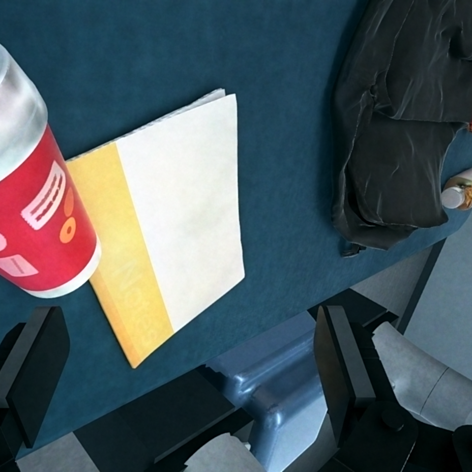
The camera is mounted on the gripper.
The surface at 140,305 lies ahead of the gripper tips, along the gripper axis, by 158 mm.
Laterally, the surface at 41,230 lies away from the gripper tips by 73 mm to the left.
The surface at 406,56 sits 465 mm from the camera.
The side offset from the fingertips to the surface at 140,305 works out to 57 mm to the left.
I need to move sideways to line up with the surface at 406,56, and the move is 216 mm to the right.
The depth of the surface at 41,230 is 196 mm.
